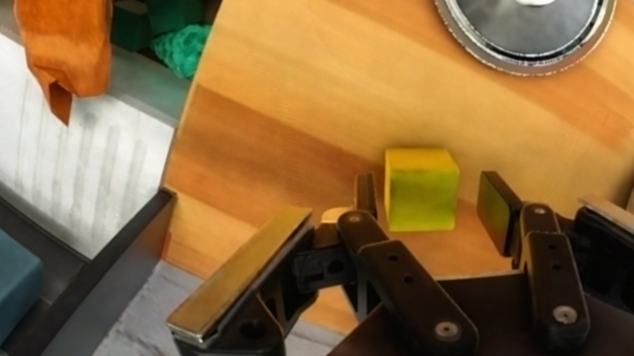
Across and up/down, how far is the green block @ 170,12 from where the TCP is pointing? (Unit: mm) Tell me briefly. About 155mm to the left and 81mm up.
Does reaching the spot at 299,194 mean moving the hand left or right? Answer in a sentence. It's left for the spot at 299,194.
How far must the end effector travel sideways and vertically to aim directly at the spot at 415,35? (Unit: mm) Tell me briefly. 4mm to the left and 64mm up, roughly.
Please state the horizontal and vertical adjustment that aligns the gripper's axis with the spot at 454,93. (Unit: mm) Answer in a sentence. Go 16mm to the right and 37mm up.
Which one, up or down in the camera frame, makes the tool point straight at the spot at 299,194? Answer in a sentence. It's down.
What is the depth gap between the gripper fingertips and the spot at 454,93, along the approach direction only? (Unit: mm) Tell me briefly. 24mm along the approach axis.
